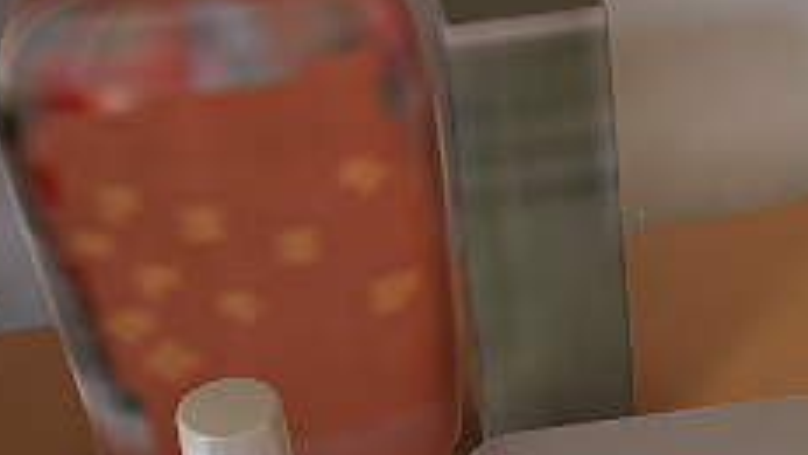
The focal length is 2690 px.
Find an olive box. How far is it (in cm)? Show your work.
Location: (557, 334)
Edge pixels: (451, 197), (619, 178)
Apparent span = sqrt((619 - 451)**2 + (197 - 178)**2) = 169 px
Actual span ~ 4.1 cm
Distance = focal length * actual span / apparent span = 2690 * 4.1 / 169 = 65.3 cm
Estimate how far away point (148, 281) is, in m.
0.646
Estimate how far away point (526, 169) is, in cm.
65.3
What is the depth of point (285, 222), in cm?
64.0
